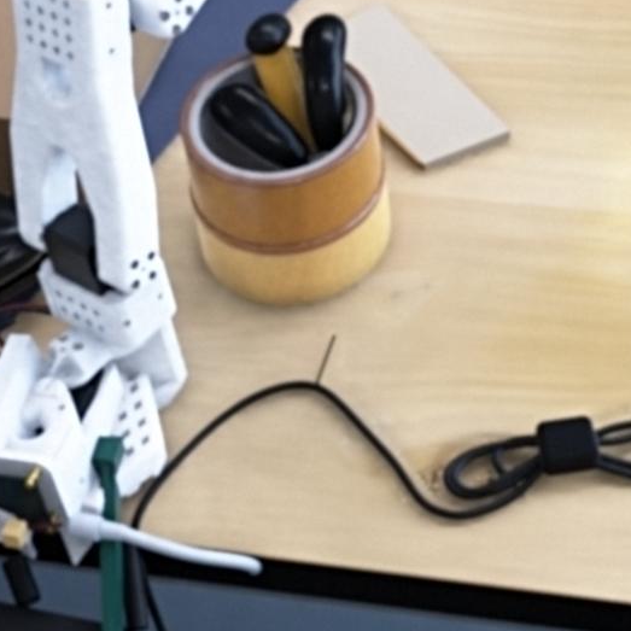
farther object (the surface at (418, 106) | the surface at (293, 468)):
surface at (418, 106)
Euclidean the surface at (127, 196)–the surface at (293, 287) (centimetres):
15.5
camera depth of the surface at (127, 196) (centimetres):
90.7
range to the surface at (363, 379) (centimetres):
101.1
